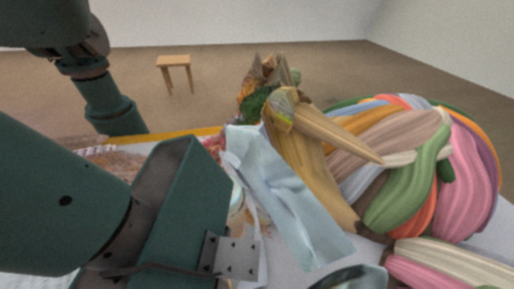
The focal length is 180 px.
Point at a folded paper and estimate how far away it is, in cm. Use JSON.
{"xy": [299, 210], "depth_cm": 21.6}
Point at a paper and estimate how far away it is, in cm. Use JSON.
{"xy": [234, 155], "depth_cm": 29.6}
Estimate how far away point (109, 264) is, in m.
0.09
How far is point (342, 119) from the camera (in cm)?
45.8
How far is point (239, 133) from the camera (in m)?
0.28
